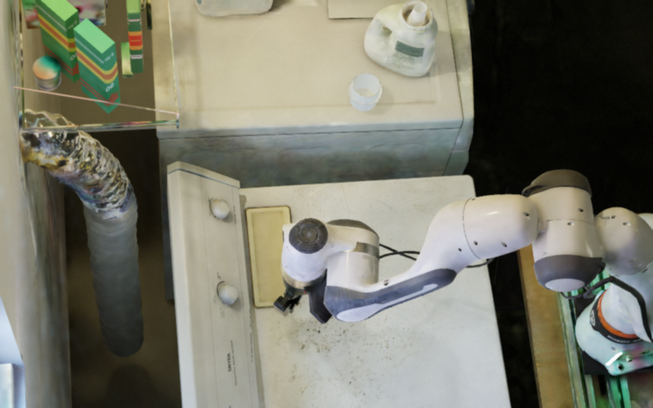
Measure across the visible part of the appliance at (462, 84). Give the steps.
Real span ≈ 27.2 cm
Edge pixels: (462, 28), (462, 152)
Span in the image = 152 − 28 = 124 px
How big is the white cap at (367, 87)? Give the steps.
Real span ≈ 8.0 cm
Edge pixels: (351, 104), (377, 78)
Span in the image = √((377 − 351)² + (104 − 78)²) = 37 px
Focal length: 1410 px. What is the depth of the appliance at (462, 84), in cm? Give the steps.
Depth = focal length × real span ÷ span in the image = 1410 × 27.2 ÷ 124 = 309.3 cm
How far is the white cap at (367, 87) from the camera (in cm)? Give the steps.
Depth = focal length × real span ÷ span in the image = 1410 × 8.0 ÷ 37 = 304.9 cm
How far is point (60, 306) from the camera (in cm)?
352.0
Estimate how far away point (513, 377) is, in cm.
385.0
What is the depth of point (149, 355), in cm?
379.7
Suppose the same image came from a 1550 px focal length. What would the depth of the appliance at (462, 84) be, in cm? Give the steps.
Depth = focal length × real span ÷ span in the image = 1550 × 27.2 ÷ 124 = 340.0 cm
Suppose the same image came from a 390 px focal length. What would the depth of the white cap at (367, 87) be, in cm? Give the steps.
Depth = focal length × real span ÷ span in the image = 390 × 8.0 ÷ 37 = 84.3 cm
